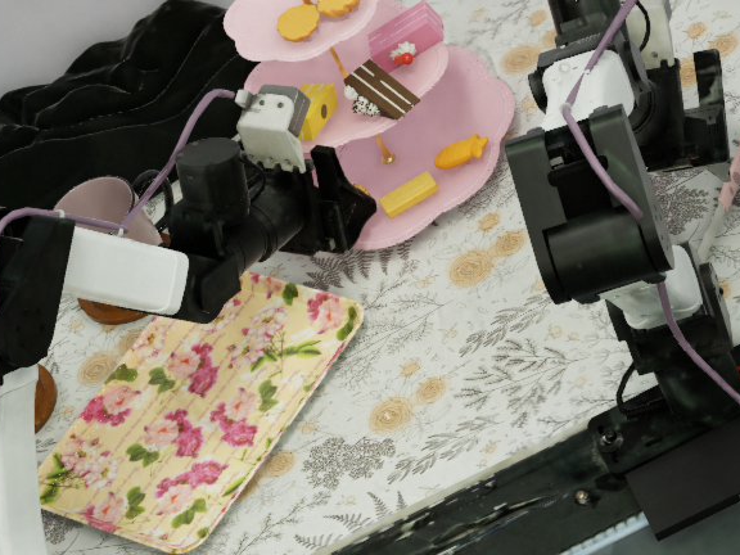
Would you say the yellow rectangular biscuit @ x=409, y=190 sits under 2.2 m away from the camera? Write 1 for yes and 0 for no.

0

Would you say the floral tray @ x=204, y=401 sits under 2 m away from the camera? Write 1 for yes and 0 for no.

0

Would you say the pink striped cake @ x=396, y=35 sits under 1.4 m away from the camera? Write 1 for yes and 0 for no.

0

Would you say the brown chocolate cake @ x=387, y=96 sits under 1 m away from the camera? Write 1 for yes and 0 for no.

0

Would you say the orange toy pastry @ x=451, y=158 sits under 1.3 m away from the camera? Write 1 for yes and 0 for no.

0

